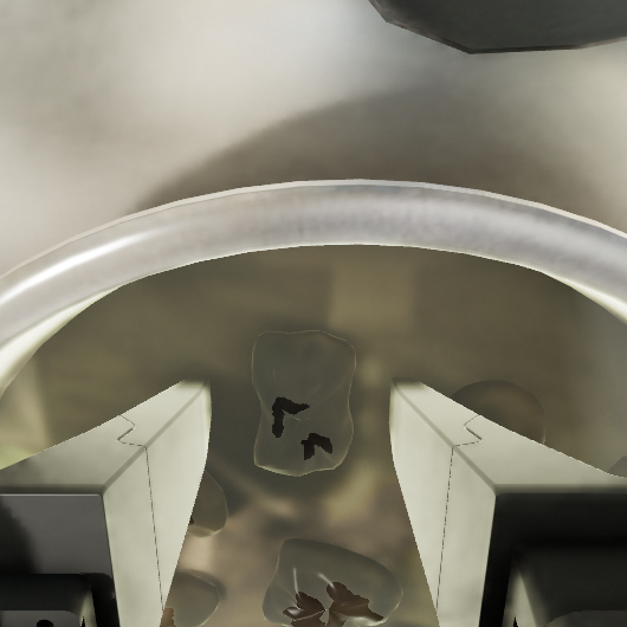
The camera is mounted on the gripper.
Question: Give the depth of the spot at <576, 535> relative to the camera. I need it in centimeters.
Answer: approximately 12.6 centimeters

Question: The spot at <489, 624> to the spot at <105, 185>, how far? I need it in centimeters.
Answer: approximately 13.0 centimeters

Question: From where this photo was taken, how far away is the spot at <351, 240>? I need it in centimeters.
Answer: approximately 14.3 centimeters

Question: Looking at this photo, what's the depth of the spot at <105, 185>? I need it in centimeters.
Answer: approximately 20.5 centimeters

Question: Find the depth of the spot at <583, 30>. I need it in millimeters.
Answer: approximately 143 millimeters

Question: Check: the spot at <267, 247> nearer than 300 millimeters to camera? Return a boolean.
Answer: true

